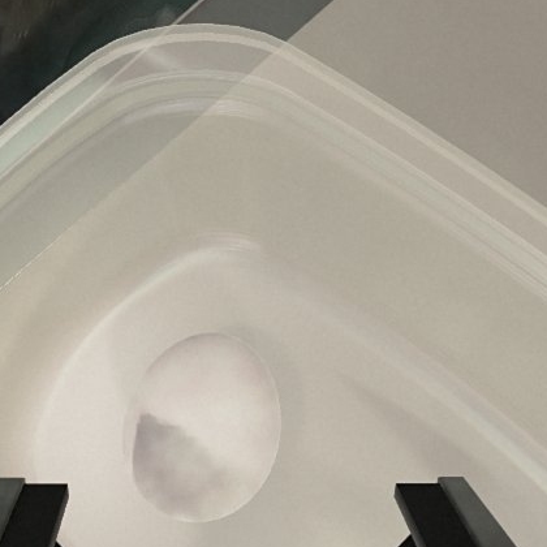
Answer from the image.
Query: Is the separation between the spot at pixel (196, 364) and the tool tip below 3 inches?
Result: Yes.
Query: Which way should I jog the tool to line it up with the spot at pixel (173, 469), left or right?
Result: Left.
Query: How far does the camera sit from the white egg @ (210, 469)?
Result: Approximately 6 inches.
